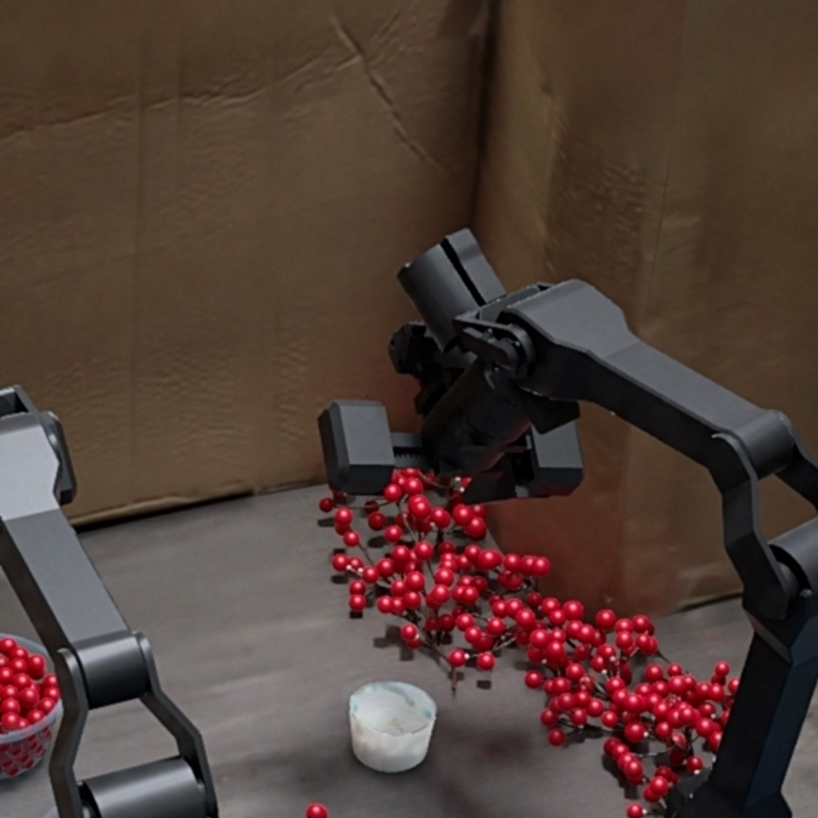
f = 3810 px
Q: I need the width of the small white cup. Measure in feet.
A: 0.2
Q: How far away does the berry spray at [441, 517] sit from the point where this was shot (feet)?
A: 9.6
